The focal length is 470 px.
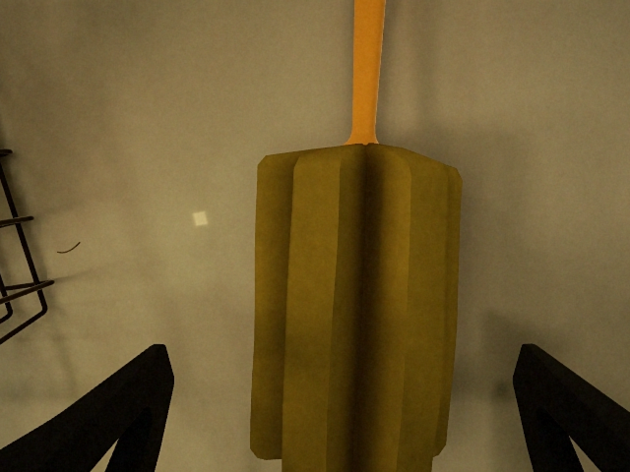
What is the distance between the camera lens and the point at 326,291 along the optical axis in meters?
0.102

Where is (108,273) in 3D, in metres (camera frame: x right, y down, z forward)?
(-0.093, 0.017, 0.216)

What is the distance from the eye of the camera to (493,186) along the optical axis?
0.447 feet

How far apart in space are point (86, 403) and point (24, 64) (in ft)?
0.594

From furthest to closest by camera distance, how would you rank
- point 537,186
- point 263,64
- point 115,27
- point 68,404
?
point 68,404
point 115,27
point 263,64
point 537,186

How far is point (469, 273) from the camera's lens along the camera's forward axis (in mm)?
145

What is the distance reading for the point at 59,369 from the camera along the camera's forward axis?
0.247 meters

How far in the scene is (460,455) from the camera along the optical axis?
159 mm

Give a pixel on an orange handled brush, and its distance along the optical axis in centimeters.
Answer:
[360,217], 10.9 centimeters

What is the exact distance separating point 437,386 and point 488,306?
4.6 cm

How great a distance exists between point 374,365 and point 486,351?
5.5 centimetres

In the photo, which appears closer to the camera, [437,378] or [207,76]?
[437,378]

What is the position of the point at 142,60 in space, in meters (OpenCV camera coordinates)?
(-0.066, -0.067, 0.183)

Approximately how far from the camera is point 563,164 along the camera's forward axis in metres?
0.127

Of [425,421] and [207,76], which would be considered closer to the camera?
[425,421]

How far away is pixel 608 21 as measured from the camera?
11.6 cm

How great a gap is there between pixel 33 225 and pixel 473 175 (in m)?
0.205

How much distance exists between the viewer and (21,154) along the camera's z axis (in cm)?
22.5
